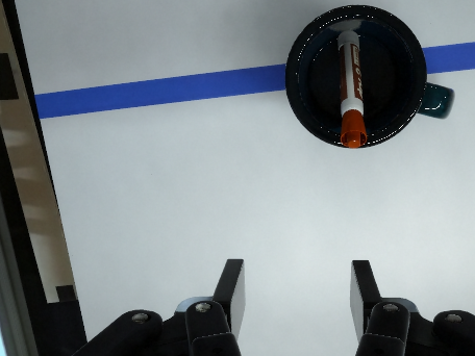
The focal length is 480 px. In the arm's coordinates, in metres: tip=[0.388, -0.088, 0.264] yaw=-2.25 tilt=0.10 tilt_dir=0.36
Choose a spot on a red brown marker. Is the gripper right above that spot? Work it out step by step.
Red brown marker: at (347, 99)
Going straight down, the gripper lands at: (321, 166)
Gap right in the image ~ 0.021 m
Gap up in the image ~ 0.067 m
Image right, in the arm's axes = (cos(yaw), sin(yaw)) = (cos(-2.25), sin(-2.25)) = (-0.628, -0.778)
Image up, in the arm's axes = (-sin(yaw), cos(yaw)) = (0.778, -0.628)
Move = gap right * image right + gap up * image up = 0.021 * (-0.628, -0.778) + 0.067 * (0.778, -0.628) = (0.039, -0.058) m
New position = tip + move = (0.388, -0.088) + (0.039, -0.058) = (0.427, -0.146) m
Distance to move = sqrt(0.039**2 + (-0.058)**2) = 0.070 m
Lined up (within 0.02 m)? 0.070 >= 0.02, so no
